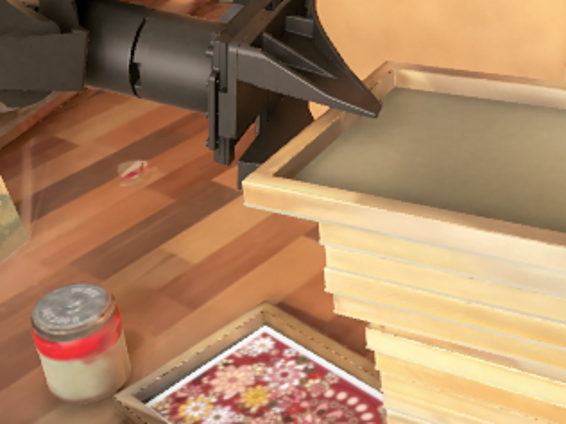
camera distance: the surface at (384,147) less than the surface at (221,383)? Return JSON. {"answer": true}
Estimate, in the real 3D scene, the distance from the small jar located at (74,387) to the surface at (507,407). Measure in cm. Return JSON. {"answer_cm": 41.0}
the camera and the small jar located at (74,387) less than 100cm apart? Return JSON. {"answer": true}
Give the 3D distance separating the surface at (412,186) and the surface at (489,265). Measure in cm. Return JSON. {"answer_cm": 6.6}
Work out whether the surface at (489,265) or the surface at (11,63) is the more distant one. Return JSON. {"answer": "surface at (11,63)"}
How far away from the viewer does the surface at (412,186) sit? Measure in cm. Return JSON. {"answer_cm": 45.0}
